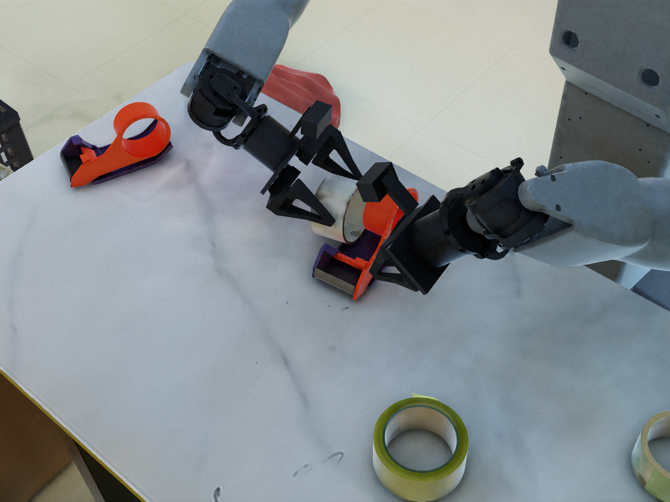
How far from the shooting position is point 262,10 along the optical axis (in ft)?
3.787

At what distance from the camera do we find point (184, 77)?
4.736 feet

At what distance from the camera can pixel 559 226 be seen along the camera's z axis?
869 millimetres

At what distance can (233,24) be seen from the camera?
112.6 cm

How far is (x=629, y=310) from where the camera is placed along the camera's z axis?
108.3cm

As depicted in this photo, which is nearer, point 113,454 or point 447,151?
point 113,454

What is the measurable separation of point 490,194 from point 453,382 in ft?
0.977

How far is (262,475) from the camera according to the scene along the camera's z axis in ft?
3.107

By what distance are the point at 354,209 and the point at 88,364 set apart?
411mm

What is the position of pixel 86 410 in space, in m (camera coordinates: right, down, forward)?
(-0.295, 0.189, 1.011)

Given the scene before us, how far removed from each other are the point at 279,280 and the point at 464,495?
1.236 feet

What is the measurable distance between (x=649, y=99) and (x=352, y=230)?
1.377 ft

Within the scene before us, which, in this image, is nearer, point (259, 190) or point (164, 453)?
point (164, 453)

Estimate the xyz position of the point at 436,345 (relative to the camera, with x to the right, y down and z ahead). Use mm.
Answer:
(125, 117, 1057)

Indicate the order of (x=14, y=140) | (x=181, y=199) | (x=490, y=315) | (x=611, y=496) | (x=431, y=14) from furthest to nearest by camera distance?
(x=431, y=14), (x=14, y=140), (x=181, y=199), (x=490, y=315), (x=611, y=496)

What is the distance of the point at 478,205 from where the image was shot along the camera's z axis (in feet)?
2.688

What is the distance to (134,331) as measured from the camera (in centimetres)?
108.7
